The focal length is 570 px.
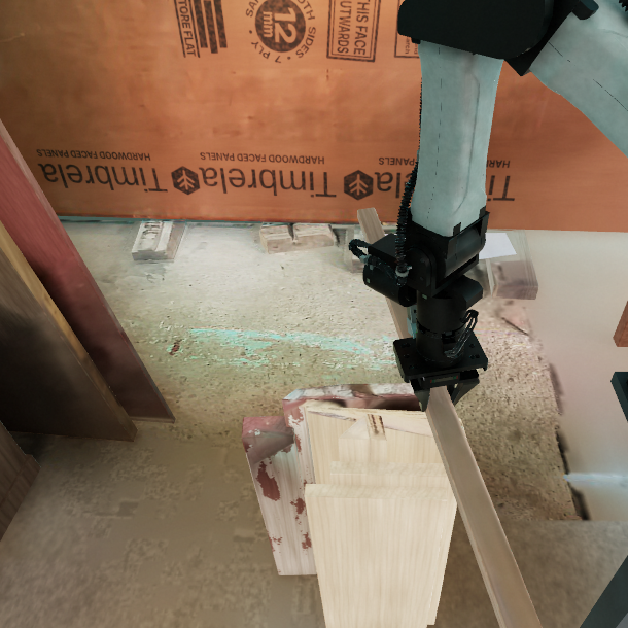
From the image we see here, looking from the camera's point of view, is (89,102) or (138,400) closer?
(138,400)

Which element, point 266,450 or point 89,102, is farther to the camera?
point 89,102

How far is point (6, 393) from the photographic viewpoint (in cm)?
136.9

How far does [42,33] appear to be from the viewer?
5.740ft

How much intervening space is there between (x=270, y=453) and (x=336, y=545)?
6.64 inches

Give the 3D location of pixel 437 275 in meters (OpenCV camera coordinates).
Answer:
(0.125, -0.039, 0.584)

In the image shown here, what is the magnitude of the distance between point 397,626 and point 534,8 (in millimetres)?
1057

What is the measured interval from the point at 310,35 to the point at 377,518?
54.00 inches

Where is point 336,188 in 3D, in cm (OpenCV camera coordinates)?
(7.5, -42.3, 194.3)

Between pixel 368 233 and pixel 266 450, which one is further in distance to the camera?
pixel 368 233

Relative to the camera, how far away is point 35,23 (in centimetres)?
173.3

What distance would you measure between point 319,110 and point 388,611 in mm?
1387

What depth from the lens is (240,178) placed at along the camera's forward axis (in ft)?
6.47

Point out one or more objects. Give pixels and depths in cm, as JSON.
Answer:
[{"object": "brown wooden stick", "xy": [484, 524], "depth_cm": 61.9}, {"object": "pale wood offcuts", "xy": [383, 537], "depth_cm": 84.1}, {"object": "gray block", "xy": [160, 243], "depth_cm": 206.6}]

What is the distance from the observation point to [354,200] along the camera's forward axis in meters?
1.96

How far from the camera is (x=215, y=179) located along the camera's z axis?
6.523ft

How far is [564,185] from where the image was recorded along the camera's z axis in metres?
1.82

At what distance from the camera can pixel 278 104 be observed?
5.853 ft
